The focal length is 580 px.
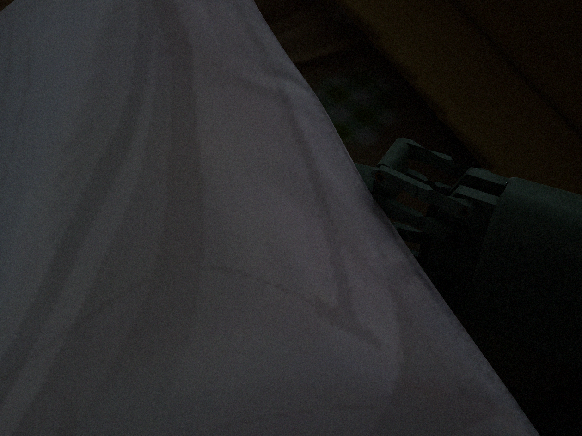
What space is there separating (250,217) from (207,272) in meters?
0.035

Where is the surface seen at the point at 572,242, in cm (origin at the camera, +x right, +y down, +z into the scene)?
(12.8, 1.1, 26.3)

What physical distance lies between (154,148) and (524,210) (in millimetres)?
187

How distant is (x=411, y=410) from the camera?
22.1cm

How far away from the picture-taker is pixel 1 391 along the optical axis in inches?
8.95

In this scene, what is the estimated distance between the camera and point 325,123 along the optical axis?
0.347 m

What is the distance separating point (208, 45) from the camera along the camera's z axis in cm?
36.7

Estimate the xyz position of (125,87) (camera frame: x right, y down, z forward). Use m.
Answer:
(-0.099, -0.078, 0.345)

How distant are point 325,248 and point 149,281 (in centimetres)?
7.8

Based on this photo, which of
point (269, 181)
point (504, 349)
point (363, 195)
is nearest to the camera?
point (269, 181)

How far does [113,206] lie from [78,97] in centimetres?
11.0

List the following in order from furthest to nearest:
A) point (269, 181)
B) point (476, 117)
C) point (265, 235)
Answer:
point (476, 117) > point (269, 181) > point (265, 235)

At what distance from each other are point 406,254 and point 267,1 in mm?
540

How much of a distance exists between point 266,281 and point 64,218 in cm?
11.0

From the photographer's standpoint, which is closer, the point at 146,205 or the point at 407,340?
the point at 407,340

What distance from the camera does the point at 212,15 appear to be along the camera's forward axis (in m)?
0.402

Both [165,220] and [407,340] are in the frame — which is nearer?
[407,340]

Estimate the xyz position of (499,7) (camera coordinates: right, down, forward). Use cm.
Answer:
(22.1, -22.4, 61.1)

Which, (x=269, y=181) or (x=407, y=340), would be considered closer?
(x=407, y=340)

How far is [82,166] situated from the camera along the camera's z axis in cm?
30.6

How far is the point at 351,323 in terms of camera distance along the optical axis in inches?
9.29

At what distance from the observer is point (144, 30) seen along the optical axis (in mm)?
388

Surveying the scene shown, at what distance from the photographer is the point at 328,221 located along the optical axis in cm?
27.1
